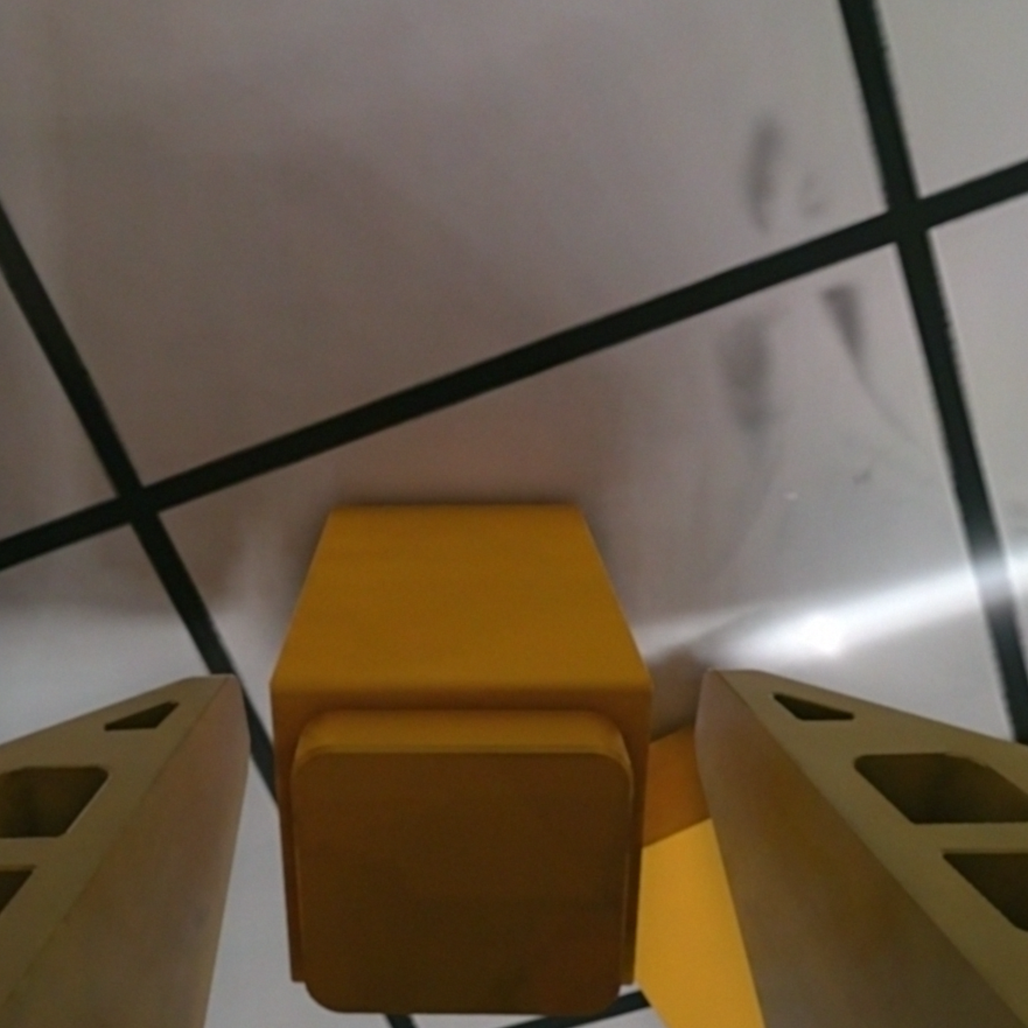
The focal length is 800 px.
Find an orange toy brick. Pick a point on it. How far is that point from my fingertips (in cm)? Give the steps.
Where the fingertips would meet: at (470, 706), depth ≈ 9.3 cm
Orange toy brick: at (480, 831), depth ≈ 6.3 cm
Forward = object depth - fingertip depth = 6.3 - 9.3 = -3.0 cm
Right of the fingertips ≈ -0.1 cm
Down from the fingertips ≈ -0.2 cm
Total distance = √(forward² + right² + down²) = √((-3.0)² + (-0.1)² + (-0.2)²) = 3.0 cm
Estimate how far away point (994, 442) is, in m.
0.099
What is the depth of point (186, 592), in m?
0.106
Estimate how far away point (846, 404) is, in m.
0.098
